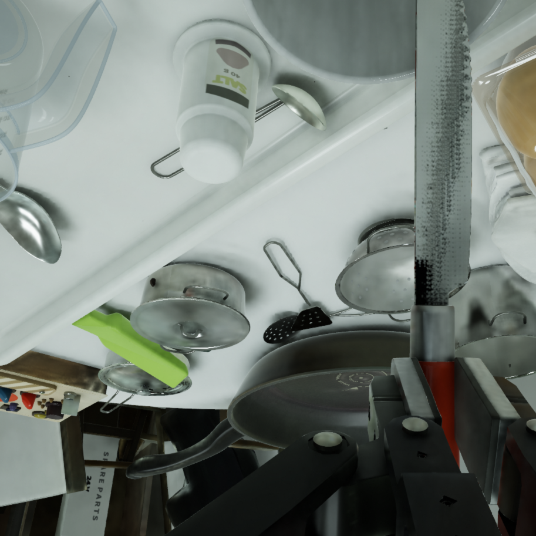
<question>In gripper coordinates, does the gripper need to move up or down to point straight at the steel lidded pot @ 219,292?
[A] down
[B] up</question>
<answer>[A] down</answer>
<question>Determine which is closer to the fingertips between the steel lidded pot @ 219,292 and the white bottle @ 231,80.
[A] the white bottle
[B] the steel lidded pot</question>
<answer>[A] the white bottle</answer>
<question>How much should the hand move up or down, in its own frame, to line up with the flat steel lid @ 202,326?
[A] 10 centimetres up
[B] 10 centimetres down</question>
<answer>[B] 10 centimetres down</answer>
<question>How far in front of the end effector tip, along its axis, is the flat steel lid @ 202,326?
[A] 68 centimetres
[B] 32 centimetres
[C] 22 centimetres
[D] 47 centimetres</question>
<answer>[B] 32 centimetres</answer>
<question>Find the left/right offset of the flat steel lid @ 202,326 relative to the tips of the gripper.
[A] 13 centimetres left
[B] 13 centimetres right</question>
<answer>[A] 13 centimetres left</answer>
